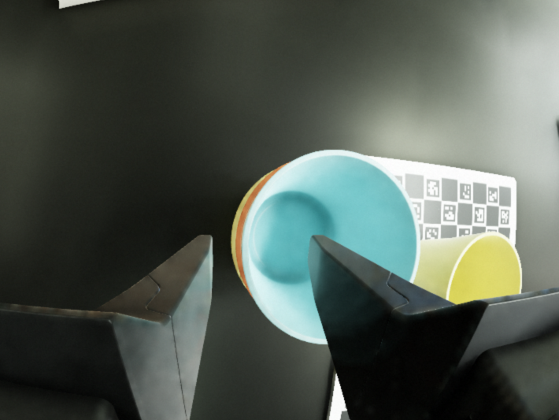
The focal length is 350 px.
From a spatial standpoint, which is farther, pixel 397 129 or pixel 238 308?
pixel 397 129

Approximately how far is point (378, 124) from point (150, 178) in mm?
184

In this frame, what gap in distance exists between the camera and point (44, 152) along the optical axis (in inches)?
8.37

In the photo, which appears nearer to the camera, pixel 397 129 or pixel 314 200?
pixel 314 200

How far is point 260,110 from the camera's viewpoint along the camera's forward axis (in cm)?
25.1

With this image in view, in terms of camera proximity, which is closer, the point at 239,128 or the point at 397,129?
the point at 239,128

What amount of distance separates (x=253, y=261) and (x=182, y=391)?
13.7cm

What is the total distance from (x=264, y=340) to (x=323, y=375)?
0.061 m

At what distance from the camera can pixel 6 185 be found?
20.4 cm

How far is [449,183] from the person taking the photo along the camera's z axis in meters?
0.283

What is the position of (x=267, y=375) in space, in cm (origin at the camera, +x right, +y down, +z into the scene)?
(-0.7, 12.9, 25.0)

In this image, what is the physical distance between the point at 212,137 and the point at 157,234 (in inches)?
3.14

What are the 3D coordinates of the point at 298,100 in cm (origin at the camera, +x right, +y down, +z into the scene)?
(1.6, -8.4, 25.8)

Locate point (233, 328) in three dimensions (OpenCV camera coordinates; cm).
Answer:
(-3.3, 8.7, 24.4)

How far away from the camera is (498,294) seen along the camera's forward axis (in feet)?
0.729

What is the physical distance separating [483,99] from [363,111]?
15.1cm

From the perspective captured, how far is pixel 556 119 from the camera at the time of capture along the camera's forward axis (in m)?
0.342

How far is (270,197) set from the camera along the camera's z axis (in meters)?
0.205

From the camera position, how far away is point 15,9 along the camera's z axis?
203 millimetres

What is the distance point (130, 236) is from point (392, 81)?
24.7 centimetres

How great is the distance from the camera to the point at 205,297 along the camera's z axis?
8.8 cm
